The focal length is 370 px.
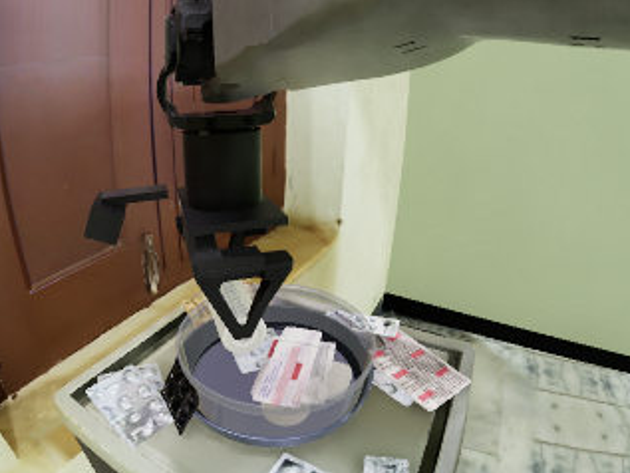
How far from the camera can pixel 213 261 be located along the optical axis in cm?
22.4

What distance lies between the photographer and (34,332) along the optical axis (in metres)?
0.43

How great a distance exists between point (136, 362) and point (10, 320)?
0.22 metres

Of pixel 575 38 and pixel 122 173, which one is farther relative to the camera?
pixel 122 173

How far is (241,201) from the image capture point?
0.25 meters

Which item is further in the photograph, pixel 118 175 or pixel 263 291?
pixel 118 175

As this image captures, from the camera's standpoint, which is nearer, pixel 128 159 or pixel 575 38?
pixel 575 38

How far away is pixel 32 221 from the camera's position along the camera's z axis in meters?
0.41

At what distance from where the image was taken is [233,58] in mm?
162

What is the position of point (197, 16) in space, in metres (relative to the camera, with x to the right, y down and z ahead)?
(-0.067, -0.133, 0.189)

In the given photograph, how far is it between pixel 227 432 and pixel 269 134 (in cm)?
78.7

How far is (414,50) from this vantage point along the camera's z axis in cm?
14.9

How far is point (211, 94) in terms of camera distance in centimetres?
21.6

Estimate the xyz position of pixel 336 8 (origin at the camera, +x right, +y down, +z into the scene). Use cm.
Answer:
(0.9, -8.1, 11.5)

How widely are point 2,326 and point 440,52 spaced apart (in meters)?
0.58

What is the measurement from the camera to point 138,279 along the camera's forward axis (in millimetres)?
623

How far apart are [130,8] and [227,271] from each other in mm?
512
